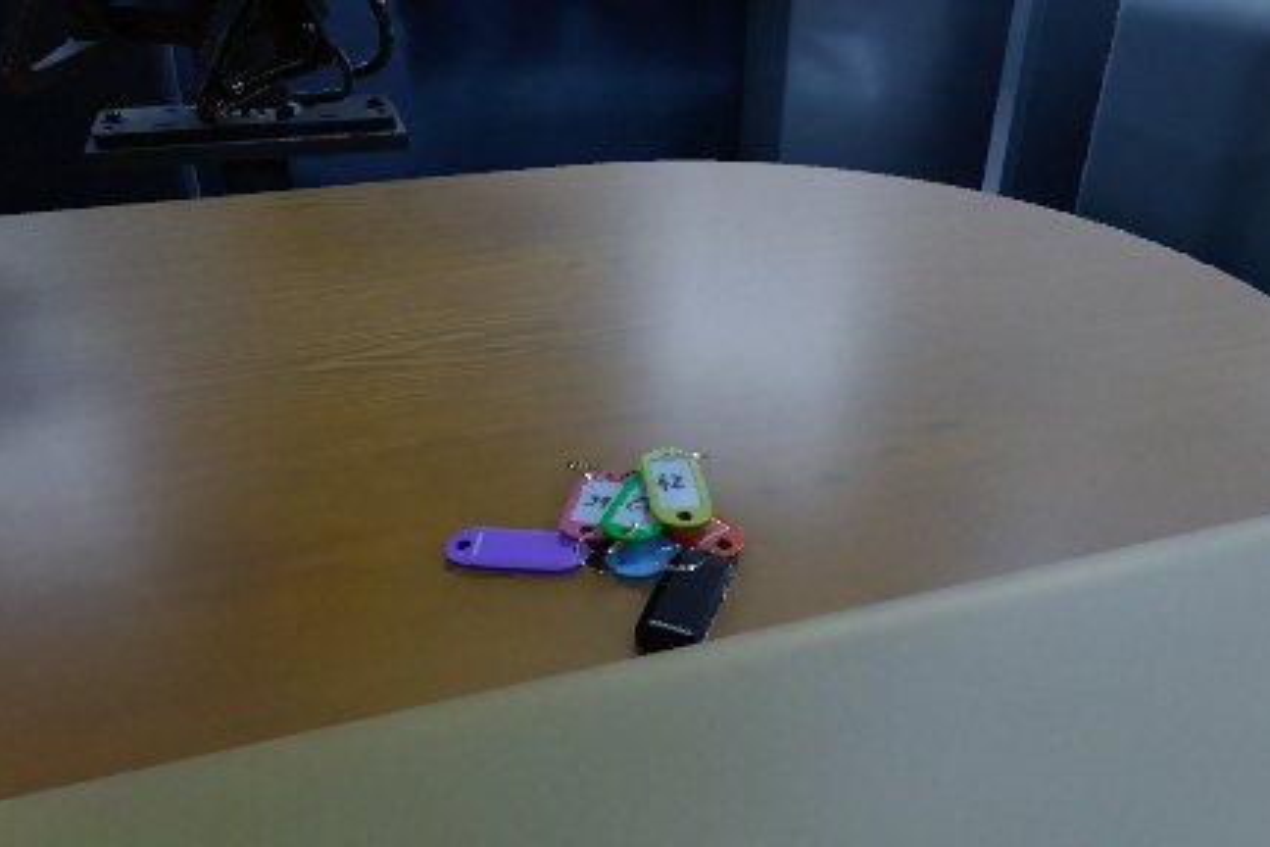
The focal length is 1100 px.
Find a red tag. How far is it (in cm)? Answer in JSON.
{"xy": [736, 539], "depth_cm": 38.3}
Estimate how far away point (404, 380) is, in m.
0.494
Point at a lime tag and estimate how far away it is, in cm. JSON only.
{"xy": [668, 489], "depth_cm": 39.7}
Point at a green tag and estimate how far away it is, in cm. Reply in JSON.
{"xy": [621, 530], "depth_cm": 38.0}
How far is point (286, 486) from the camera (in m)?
0.418
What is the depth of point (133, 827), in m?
0.170
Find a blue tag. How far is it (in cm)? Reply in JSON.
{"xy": [645, 557], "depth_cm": 37.7}
